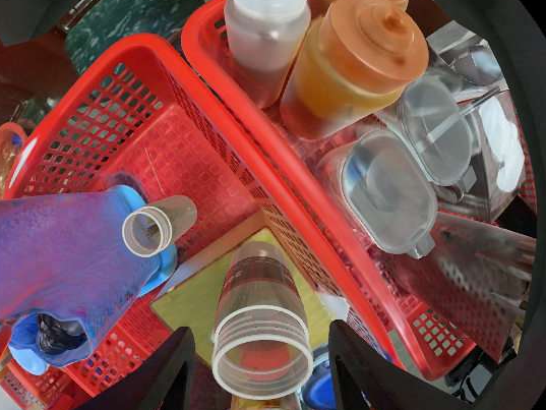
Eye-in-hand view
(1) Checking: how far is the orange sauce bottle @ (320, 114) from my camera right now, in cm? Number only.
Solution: 15.4
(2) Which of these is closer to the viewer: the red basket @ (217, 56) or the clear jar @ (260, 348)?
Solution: clear jar
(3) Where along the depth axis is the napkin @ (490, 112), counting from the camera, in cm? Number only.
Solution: 15.8
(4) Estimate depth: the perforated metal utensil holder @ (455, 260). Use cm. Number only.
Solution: 17.0
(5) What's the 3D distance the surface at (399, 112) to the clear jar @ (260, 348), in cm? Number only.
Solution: 19.0
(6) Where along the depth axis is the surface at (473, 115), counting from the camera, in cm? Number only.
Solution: 15.7
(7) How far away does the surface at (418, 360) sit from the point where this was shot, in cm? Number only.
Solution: 18.0
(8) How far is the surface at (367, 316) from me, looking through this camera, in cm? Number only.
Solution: 16.0
